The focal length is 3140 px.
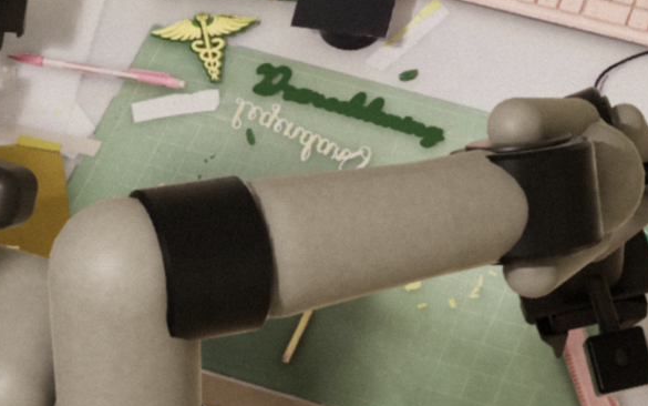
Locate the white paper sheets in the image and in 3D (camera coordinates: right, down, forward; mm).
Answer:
(50, 99), at (-220, -83, 2526)

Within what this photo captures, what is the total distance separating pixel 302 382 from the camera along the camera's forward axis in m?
2.346

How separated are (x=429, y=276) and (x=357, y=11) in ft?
2.465

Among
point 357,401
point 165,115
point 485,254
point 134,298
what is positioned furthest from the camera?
point 165,115

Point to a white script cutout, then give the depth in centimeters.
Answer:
(318, 149), 247.8 centimeters

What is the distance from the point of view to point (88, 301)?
169.6 cm

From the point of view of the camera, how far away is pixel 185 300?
1.701 meters

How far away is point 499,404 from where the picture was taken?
2.326 m

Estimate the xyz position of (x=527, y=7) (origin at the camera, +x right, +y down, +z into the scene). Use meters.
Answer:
(0.166, -0.159, 2.547)

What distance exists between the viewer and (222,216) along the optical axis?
171.2 cm

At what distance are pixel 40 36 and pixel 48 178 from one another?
15.0cm

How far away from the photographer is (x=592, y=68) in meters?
2.521

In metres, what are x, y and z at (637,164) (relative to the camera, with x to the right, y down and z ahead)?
(0.190, -0.023, 1.895)

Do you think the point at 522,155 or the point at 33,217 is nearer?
the point at 522,155

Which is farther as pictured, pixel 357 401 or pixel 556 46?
pixel 556 46

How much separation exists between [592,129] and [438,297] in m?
0.512

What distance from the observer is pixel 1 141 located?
8.209 ft

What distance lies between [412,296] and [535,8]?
29.6 cm

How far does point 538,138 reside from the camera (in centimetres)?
183.8
